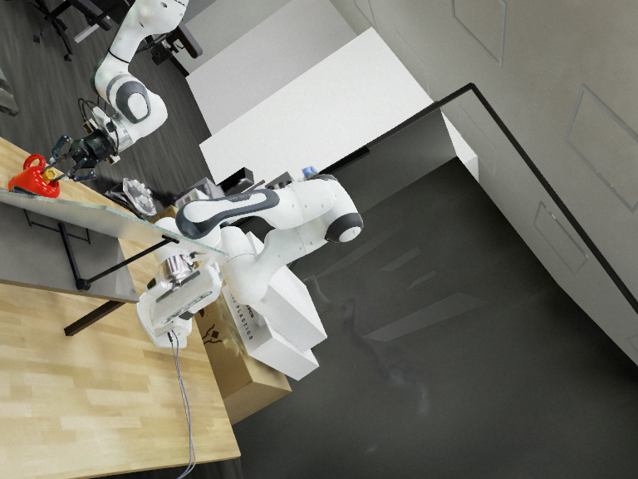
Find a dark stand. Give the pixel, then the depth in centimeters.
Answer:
(37,255), 79.3 centimeters

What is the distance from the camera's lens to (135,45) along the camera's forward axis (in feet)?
3.89

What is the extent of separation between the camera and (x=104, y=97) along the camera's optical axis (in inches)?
45.93

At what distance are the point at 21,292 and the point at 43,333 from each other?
104mm

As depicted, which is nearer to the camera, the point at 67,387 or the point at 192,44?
the point at 67,387

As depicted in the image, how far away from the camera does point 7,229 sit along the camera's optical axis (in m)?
0.76

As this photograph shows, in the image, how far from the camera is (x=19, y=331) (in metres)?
0.91

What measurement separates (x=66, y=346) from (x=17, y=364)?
5.88 inches

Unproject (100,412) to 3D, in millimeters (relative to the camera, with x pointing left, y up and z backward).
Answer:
(494, -388, -1007)

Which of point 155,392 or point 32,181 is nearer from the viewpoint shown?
point 32,181

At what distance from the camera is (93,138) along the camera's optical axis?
116.0 cm

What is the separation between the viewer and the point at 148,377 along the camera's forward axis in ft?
4.06

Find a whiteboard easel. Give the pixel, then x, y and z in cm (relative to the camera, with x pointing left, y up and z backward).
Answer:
(62, 210), at (42.7, 4.8, -73.5)

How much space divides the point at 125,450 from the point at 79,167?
27.74 inches

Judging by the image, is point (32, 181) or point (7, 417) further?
point (32, 181)

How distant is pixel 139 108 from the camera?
1.16m

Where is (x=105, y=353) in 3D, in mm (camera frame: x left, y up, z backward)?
(541, -285, -1125)

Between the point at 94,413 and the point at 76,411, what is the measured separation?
0.05 meters

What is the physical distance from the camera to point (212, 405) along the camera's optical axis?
1.47 meters
